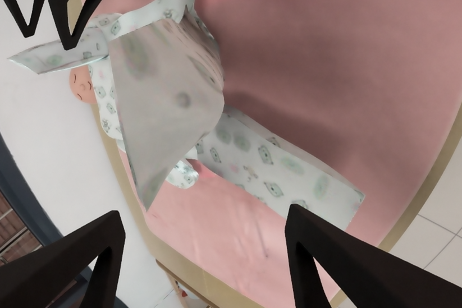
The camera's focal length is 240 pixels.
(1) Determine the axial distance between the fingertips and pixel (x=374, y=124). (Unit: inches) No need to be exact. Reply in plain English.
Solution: 5 inches more.
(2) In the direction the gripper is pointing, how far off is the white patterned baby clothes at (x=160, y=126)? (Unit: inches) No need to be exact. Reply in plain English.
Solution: The white patterned baby clothes at (x=160, y=126): 1 inch.
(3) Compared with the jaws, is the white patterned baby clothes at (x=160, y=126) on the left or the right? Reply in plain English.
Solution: From what I can see, left.
